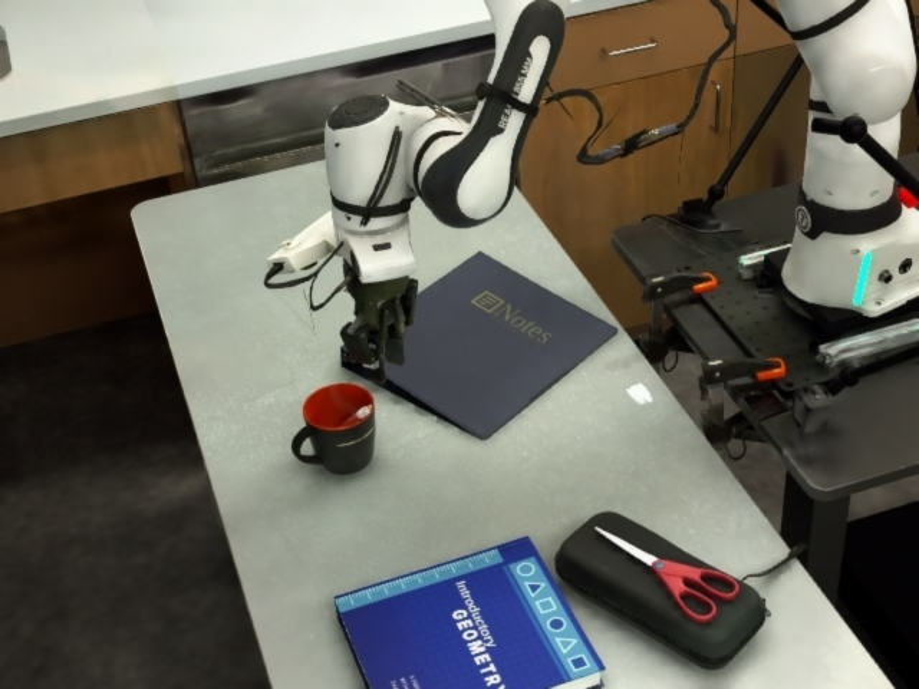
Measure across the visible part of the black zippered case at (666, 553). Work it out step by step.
Physical size ≈ 22.6 cm
Endpoints: (599, 513), (770, 615)
Size in the image = √((770 − 599)² + (615 − 513)²) = 199 px
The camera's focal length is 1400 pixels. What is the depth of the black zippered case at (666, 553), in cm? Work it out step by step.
Distance = focal length × physical size / size in the image = 1400 × 22.6 / 199 = 159.0 cm
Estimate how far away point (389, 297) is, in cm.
163.6
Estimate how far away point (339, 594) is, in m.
1.614
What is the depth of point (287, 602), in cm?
161.1
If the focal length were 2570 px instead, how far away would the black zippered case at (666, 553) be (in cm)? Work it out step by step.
Distance = focal length × physical size / size in the image = 2570 × 22.6 / 199 = 291.9 cm
